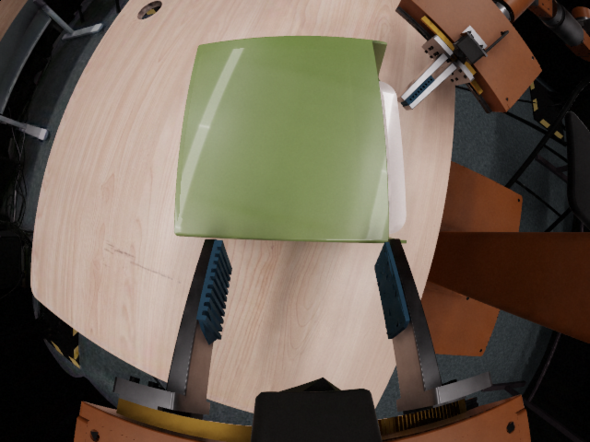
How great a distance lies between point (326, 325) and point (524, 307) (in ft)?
1.031

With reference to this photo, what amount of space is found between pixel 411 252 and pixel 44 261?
54.8 centimetres

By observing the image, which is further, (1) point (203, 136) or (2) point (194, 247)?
(2) point (194, 247)

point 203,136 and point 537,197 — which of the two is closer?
point 203,136

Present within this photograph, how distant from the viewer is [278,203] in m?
0.139

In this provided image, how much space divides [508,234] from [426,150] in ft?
0.855

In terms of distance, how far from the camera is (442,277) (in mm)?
528

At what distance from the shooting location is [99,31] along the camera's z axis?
0.917 meters

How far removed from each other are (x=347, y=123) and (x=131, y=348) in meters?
0.365

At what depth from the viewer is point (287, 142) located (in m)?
0.141

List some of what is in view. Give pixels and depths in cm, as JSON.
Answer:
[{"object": "green box", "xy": [248, 171], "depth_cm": 14.0}, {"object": "chair", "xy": [577, 202], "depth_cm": 42.2}]

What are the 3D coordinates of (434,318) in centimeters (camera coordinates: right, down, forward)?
(39.7, 27.7, 61.0)

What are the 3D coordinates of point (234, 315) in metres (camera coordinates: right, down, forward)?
(-0.068, 0.106, 0.265)

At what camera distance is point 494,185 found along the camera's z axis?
61.9 centimetres

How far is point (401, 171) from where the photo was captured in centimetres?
18.6

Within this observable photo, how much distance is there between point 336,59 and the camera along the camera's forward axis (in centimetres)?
14.3

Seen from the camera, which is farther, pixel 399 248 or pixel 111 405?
pixel 111 405

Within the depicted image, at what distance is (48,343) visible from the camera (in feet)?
2.867
